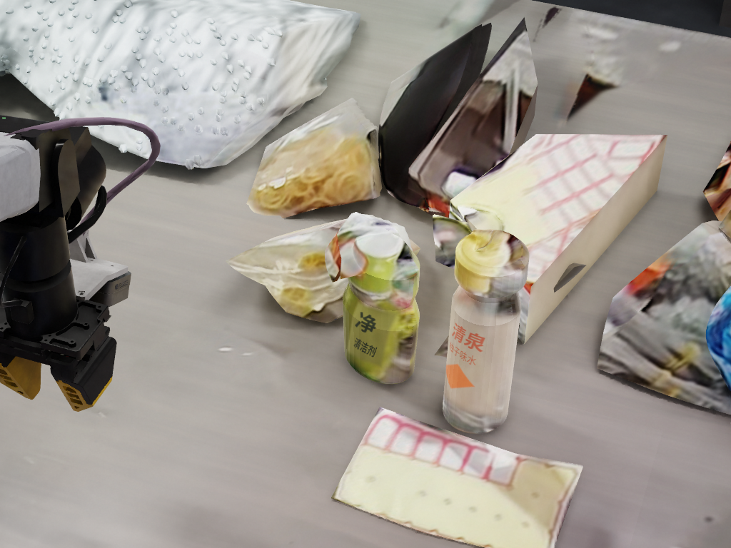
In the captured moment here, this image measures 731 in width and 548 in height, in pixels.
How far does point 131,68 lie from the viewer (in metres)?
1.651

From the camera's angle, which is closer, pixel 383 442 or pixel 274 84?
pixel 383 442

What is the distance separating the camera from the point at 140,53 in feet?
5.468

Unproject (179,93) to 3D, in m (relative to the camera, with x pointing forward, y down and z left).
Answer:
(1.646, -0.207, 0.213)

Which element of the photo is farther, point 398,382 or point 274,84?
point 274,84

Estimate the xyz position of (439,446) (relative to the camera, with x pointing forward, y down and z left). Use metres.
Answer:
(1.333, 0.160, -0.069)

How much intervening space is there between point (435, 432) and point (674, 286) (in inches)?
11.85

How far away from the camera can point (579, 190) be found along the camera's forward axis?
4.960ft

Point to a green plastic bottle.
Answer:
[385, 295]

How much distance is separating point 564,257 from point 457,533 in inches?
13.09

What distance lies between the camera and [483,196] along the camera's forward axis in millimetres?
1494

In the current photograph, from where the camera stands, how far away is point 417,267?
132.5 cm

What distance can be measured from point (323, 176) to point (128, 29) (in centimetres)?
30.4

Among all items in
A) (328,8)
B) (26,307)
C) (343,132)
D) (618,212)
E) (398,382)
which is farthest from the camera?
(328,8)

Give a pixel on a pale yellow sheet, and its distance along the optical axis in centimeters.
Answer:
(399, 479), 130.1 centimeters

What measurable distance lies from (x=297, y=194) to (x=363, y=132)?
11.3 cm

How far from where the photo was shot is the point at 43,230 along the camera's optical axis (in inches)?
42.66

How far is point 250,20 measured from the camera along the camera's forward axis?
1.746 m

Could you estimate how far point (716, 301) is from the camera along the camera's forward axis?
56.48 inches

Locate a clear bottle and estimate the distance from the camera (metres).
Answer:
[477,371], 1.298 metres
